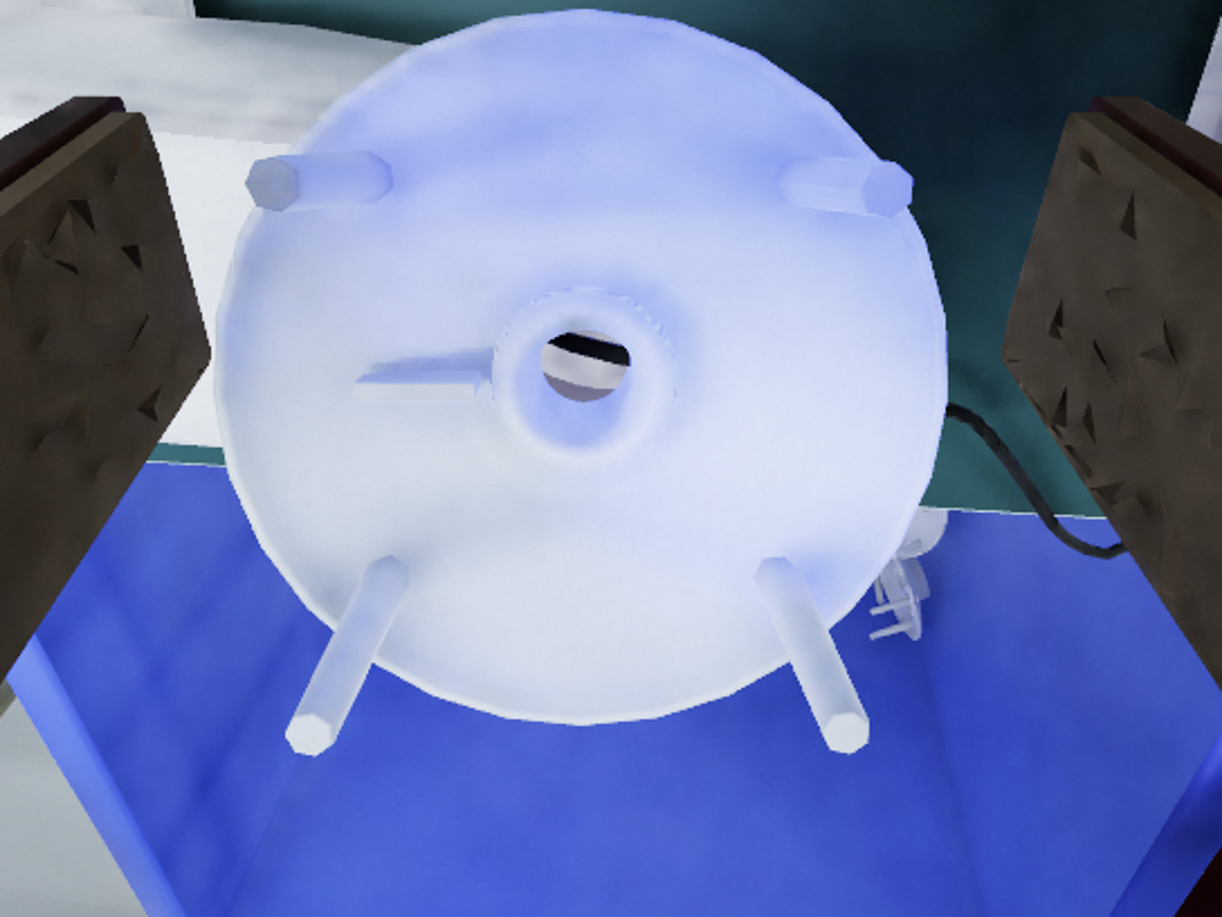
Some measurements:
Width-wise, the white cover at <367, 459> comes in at 8.5 centimetres.
